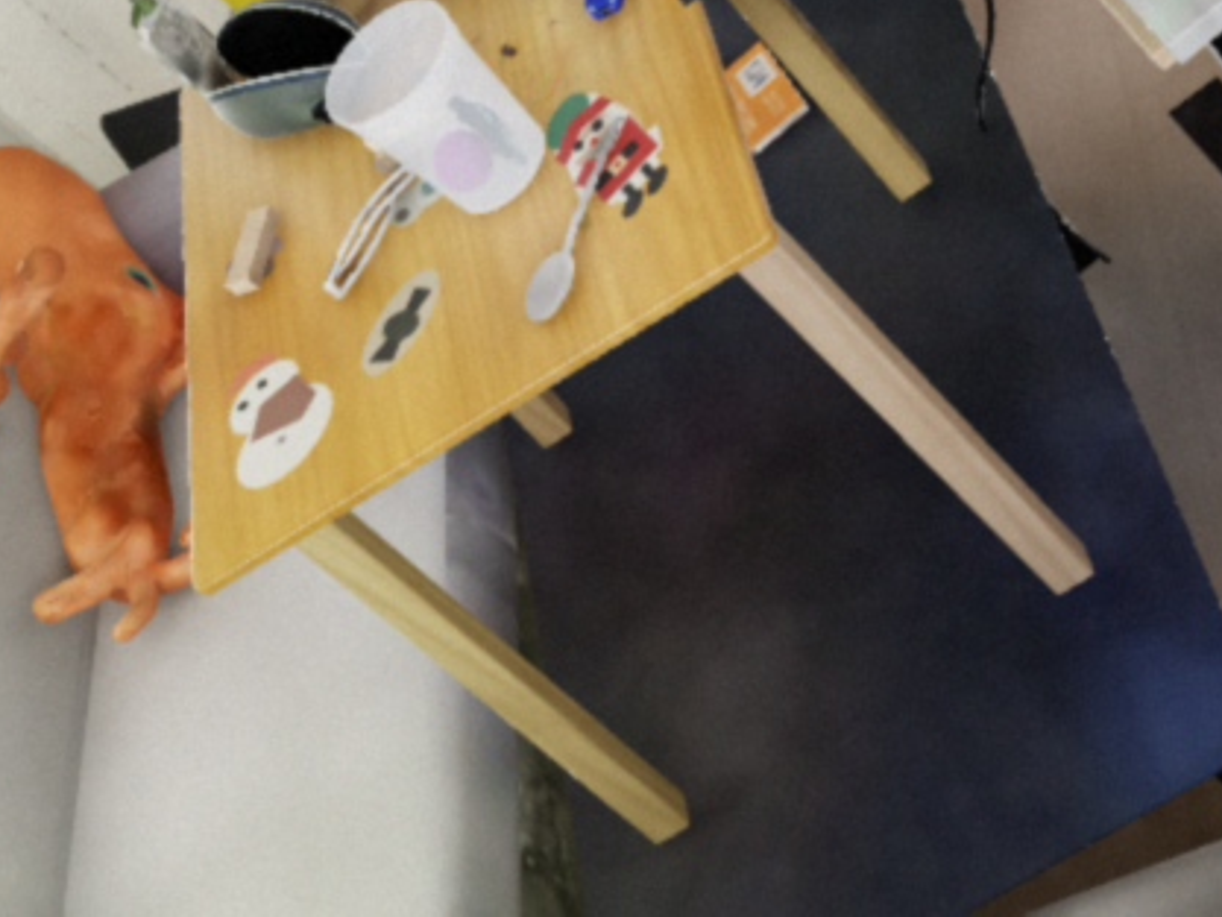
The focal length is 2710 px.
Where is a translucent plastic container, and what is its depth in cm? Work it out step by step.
Location: (420, 65)
Opposite edges: (357, 33), (516, 192)
Span in pixels = sqrt((516 - 357)^2 + (192 - 33)^2) = 225 px
Real span ≈ 16.9 cm
Depth = focal length * real span / span in pixels = 2710 * 16.9 / 225 = 203.6 cm
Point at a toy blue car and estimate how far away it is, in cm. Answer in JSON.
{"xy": [602, 1], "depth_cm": 210.5}
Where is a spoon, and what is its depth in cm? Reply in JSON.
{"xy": [537, 303], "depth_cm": 194.7}
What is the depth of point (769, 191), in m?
2.741
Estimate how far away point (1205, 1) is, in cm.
205.9
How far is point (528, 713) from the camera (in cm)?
218.9
